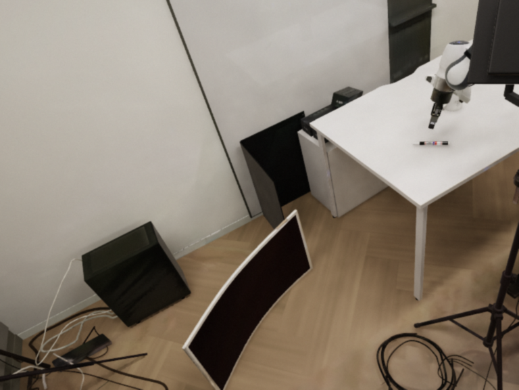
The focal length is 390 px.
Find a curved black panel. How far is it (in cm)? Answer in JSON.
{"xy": [217, 327], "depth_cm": 173.3}
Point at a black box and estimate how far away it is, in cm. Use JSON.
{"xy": [131, 289], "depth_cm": 211.2}
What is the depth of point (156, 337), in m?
2.193
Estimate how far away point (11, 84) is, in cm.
166.5
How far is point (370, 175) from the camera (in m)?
2.442
